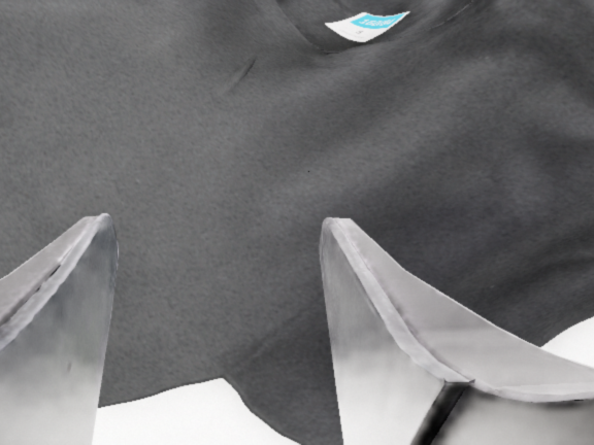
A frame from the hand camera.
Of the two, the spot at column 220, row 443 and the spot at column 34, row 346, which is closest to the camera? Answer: the spot at column 34, row 346
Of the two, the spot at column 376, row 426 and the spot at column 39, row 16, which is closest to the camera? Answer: the spot at column 376, row 426
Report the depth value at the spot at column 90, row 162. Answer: approx. 23.9 centimetres
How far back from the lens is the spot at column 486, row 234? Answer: approx. 24.6 centimetres
